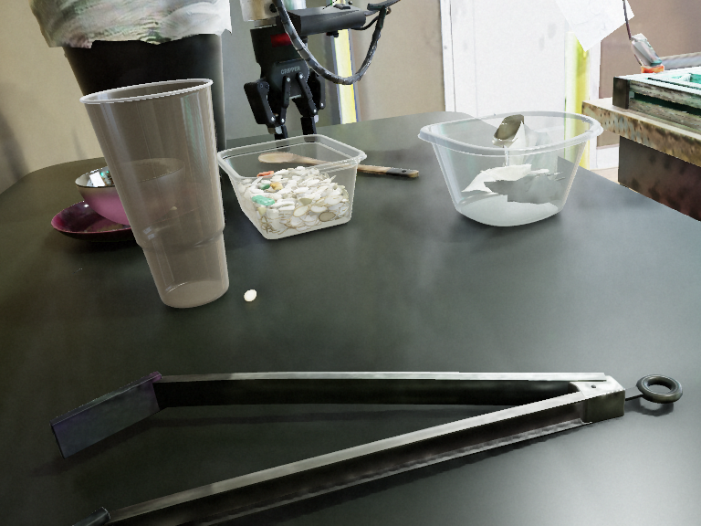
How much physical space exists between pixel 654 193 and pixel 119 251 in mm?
622

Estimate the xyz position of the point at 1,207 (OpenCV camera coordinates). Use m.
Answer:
(-0.499, -0.079, 0.924)

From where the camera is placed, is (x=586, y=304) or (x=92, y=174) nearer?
(x=586, y=304)

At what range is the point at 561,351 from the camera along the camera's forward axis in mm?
403

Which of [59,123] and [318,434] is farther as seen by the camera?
[59,123]

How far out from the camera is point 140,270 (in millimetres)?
626

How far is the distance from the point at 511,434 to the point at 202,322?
27.1cm

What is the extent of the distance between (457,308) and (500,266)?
83 mm

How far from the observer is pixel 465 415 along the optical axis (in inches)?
13.94

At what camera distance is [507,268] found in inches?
20.88

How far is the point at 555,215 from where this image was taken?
0.632 meters

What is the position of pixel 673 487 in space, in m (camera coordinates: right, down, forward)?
(0.149, 0.103, 0.287)

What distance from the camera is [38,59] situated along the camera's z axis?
1.286 metres

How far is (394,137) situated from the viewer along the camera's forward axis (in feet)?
3.511

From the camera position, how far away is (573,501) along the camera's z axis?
0.940ft

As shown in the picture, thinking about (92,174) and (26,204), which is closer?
(92,174)

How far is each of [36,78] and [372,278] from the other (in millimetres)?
1023

